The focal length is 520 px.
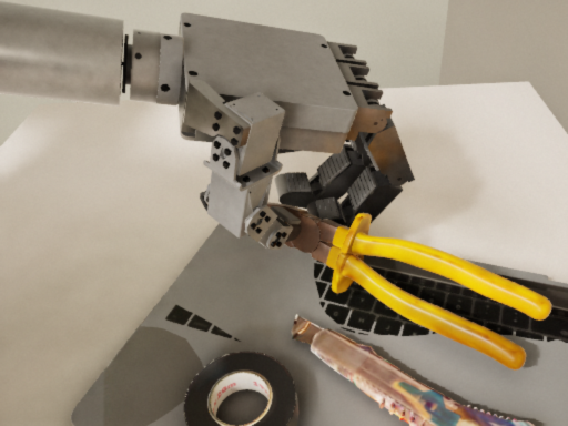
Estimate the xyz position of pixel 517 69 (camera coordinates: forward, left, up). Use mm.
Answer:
(723, -324, 199)

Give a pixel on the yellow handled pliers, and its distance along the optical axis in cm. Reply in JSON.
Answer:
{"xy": [334, 241], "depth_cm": 36.2}

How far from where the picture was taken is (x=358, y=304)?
1.256 ft

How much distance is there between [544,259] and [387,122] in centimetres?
19.5

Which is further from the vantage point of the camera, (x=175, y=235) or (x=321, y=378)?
(x=175, y=235)

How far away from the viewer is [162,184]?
1.799ft

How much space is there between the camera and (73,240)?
19.18 inches

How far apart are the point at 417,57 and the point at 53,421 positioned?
42.44 inches

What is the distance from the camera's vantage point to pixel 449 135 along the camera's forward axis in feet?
1.909

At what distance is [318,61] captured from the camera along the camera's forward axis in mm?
341

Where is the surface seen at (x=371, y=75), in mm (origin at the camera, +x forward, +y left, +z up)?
(1220, -204, 321)

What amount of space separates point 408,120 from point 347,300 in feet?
0.998

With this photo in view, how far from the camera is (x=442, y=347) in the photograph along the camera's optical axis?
348 millimetres

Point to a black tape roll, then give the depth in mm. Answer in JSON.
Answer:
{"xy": [254, 369], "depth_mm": 323}

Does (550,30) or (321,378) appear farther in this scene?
(550,30)

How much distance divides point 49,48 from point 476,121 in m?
0.476

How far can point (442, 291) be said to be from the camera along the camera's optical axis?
0.387 m

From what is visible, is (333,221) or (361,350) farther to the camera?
(333,221)

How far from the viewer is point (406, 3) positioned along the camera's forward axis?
1.115m

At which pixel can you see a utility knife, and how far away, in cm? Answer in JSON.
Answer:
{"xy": [408, 397], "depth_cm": 30.5}
